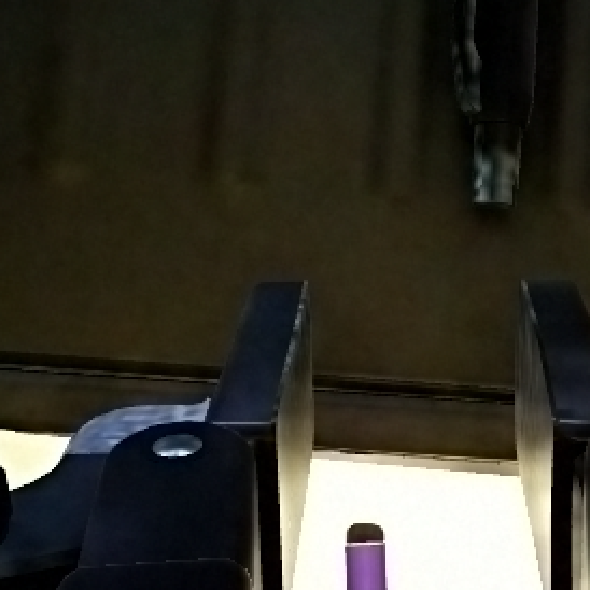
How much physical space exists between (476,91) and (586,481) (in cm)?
10.7

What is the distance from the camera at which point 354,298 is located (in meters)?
0.198

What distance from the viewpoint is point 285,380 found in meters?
0.116

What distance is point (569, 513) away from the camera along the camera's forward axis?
0.355 ft

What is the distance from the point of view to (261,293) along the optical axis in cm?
13.6

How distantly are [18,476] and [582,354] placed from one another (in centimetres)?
37.1

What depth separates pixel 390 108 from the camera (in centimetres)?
20.0

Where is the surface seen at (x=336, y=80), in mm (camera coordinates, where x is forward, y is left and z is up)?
(203, -7, 36)

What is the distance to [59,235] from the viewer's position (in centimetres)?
20.4

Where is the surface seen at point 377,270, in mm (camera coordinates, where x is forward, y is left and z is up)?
(198, -14, 4)

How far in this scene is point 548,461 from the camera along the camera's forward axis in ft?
0.363

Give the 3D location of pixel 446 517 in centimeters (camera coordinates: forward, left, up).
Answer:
(44.1, -5.5, -8.0)

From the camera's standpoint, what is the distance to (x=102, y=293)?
20.2cm

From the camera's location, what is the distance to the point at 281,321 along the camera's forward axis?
0.422 ft

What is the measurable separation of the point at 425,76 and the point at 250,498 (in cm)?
12.1
